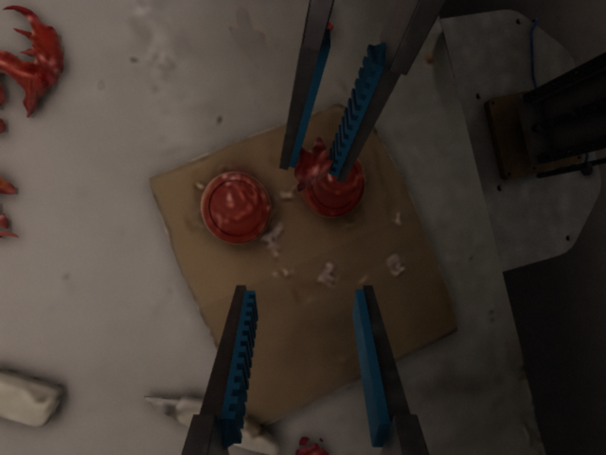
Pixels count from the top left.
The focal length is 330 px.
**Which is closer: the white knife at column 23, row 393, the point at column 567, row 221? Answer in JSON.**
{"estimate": "white knife at column 23, row 393"}

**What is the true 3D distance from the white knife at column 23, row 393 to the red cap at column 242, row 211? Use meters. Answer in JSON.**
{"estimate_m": 0.151}

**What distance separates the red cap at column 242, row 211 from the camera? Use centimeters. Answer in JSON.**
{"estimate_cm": 18.5}

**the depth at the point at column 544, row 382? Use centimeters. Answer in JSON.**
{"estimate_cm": 113.6}

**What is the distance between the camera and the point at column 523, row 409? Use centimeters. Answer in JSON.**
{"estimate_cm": 22.8}

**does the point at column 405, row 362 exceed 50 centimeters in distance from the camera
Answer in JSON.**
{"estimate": false}

